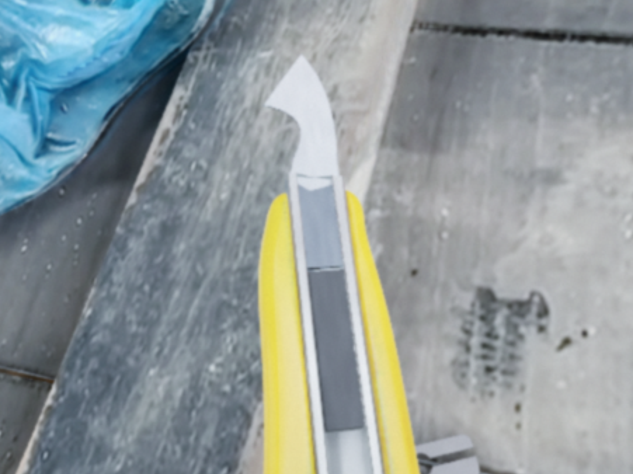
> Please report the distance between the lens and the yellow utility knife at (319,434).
I'd say 87 mm.
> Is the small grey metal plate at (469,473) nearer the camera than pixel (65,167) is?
yes
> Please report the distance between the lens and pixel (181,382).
Pixel (181,382) sits about 175 mm away.
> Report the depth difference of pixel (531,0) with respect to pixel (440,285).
30 mm farther.
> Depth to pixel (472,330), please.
Around 178 mm.
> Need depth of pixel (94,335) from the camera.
186 mm.
